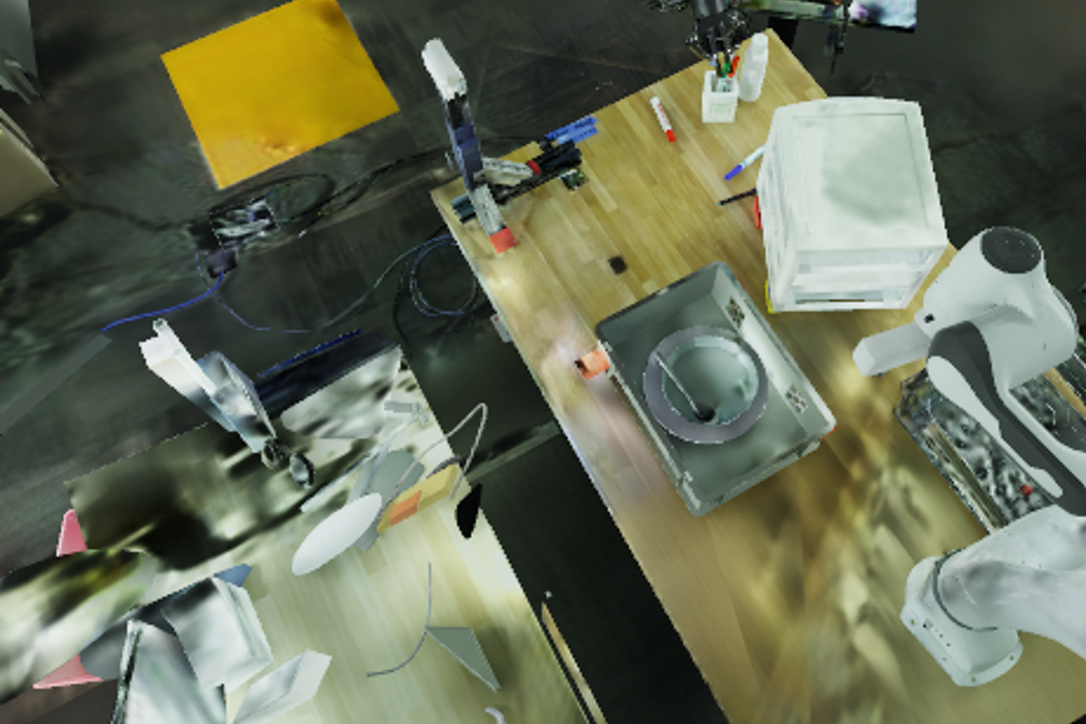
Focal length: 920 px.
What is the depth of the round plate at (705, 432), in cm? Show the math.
Actual size ≈ 24.3 cm
Edge pixels: (643, 384), (767, 384)
Size in the image = 767 - 643 = 124 px
Depth = focal length * actual size / size in the image = 920 * 24.3 / 124 = 180.3 cm
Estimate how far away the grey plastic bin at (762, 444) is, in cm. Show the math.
Actual size ≈ 41.2 cm
Edge pixels: (657, 292), (768, 476)
Size in the image = sqrt((768 - 657)^2 + (476 - 292)^2) = 215 px
Depth = focal length * actual size / size in the image = 920 * 41.2 / 215 = 176.3 cm
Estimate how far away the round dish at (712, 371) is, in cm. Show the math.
Actual size ≈ 18.8 cm
Edge pixels: (662, 382), (757, 382)
Size in the image = 757 - 662 = 95 px
Depth = focal length * actual size / size in the image = 920 * 18.8 / 95 = 182.1 cm
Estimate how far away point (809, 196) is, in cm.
166.5
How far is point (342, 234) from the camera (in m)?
2.855
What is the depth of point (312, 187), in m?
2.926
